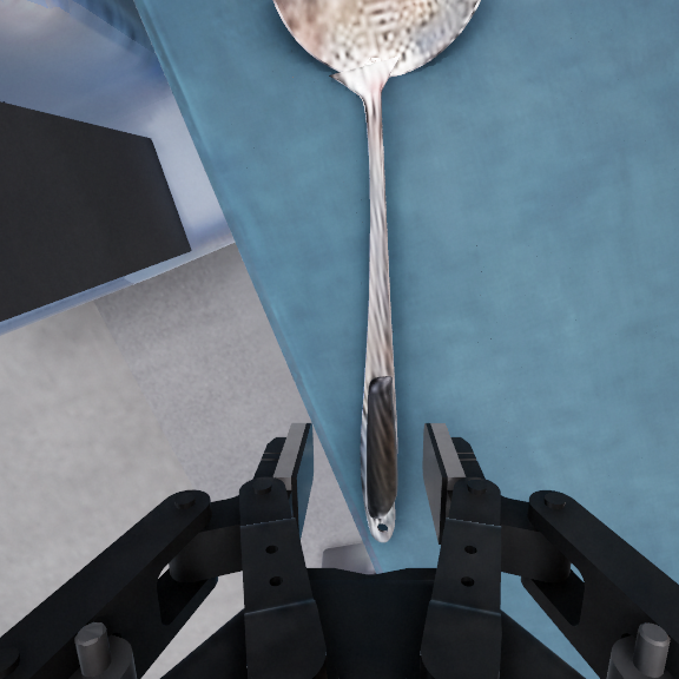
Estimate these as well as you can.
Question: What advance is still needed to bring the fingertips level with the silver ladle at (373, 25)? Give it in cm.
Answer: ~7.0 centimeters

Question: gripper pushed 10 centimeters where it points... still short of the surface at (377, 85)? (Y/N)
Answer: N

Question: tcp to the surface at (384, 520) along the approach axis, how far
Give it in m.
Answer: ~0.065 meters

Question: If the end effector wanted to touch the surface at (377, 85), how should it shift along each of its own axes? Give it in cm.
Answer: right: 0.4 centimeters, up: 12.6 centimeters, forward: 6.9 centimeters

